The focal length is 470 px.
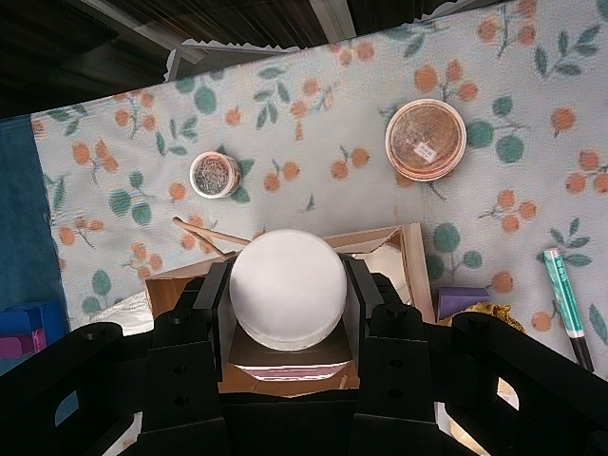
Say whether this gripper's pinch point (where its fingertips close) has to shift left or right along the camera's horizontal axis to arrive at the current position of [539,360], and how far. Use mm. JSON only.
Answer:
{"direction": "right", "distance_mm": 52}

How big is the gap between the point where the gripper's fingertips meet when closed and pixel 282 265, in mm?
14

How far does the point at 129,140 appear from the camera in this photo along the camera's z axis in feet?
2.12

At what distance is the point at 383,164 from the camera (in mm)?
568

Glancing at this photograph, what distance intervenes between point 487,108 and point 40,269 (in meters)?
0.65

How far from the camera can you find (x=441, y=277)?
1.836ft

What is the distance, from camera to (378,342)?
92mm

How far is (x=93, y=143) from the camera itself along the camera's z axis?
0.66 m

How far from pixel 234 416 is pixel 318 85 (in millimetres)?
541

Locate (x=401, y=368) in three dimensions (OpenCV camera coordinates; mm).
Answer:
(17, 25, 84)

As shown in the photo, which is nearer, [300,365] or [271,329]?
[271,329]

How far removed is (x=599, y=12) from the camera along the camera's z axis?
50.1cm

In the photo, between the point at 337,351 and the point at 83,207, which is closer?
the point at 337,351

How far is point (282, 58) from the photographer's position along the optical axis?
23.17 inches

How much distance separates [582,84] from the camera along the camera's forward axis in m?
0.51

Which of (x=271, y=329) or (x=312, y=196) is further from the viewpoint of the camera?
(x=312, y=196)

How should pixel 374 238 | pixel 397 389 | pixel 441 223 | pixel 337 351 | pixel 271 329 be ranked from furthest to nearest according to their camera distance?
pixel 441 223
pixel 374 238
pixel 337 351
pixel 271 329
pixel 397 389

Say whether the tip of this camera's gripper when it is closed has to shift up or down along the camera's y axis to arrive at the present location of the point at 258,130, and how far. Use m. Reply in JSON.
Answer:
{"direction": "up", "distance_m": 0.147}

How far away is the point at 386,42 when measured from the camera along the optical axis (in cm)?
55.6

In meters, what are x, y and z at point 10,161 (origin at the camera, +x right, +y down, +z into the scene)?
(-0.435, -0.099, 0.698)

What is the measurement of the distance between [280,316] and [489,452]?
6.4 cm

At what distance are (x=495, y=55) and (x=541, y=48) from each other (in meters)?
0.05

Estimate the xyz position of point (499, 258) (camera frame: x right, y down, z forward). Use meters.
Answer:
(0.225, 0.036, 0.543)

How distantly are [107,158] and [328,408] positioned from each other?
2.135ft

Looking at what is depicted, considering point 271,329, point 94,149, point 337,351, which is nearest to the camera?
point 271,329

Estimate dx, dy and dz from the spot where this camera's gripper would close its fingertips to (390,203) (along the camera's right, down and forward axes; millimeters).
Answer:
(110, -51, 414)

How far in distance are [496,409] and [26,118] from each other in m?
0.76
